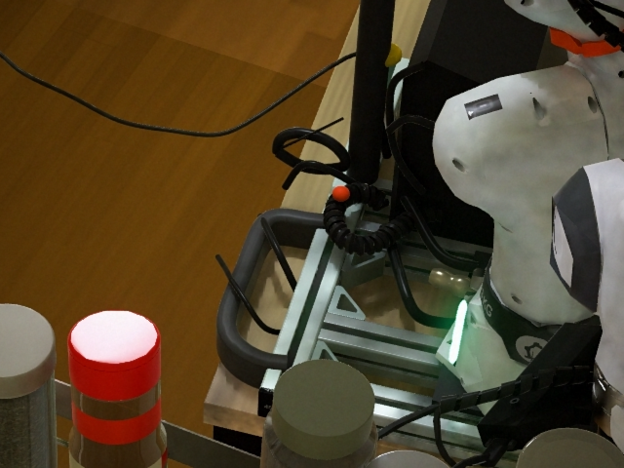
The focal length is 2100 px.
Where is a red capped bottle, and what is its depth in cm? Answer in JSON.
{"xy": [97, 367], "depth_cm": 87.1}
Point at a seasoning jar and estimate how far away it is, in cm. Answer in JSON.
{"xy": [1, 401], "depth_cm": 90.8}
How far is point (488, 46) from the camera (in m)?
2.068
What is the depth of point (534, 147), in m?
1.712
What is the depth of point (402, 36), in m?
2.421
